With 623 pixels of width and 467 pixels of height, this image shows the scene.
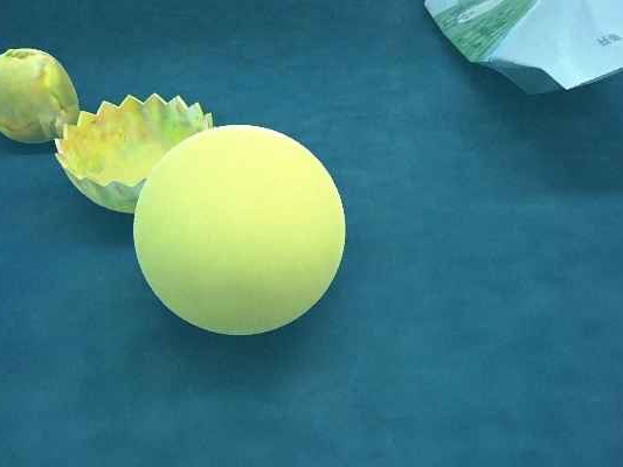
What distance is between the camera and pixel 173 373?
0.151m

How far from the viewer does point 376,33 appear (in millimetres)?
294

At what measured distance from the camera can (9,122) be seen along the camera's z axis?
0.213 m

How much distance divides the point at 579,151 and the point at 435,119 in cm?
5.3

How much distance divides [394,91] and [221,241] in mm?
149

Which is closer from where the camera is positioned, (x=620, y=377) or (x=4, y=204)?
(x=620, y=377)

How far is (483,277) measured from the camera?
0.174 metres

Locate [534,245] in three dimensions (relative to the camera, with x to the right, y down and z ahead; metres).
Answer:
(0.066, 0.004, 0.183)

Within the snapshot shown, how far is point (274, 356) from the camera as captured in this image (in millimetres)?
154

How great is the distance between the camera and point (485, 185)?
0.205 metres

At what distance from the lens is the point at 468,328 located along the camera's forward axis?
16.0 centimetres

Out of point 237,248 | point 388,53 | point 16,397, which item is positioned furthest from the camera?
point 388,53

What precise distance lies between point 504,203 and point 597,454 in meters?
0.086

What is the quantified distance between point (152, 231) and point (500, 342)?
0.090 m

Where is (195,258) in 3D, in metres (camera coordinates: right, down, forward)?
(-0.024, 0.005, 0.127)

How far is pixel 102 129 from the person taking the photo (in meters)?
0.202

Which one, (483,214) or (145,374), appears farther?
(483,214)
